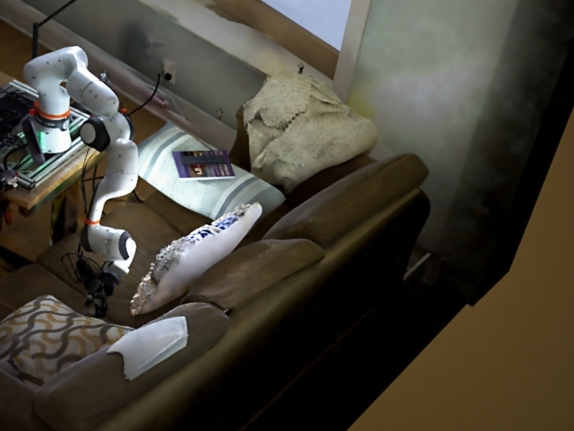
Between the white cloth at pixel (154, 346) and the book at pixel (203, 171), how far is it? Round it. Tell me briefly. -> Around 1.2 m, point to point.
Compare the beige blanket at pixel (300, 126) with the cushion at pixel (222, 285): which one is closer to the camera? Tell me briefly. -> That would be the cushion.
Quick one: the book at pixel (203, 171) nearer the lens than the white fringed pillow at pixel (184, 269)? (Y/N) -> N
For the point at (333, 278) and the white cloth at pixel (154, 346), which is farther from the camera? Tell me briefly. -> The point at (333, 278) sits farther back.
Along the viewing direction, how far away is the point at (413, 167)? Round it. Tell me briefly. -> It's about 4.5 m away.
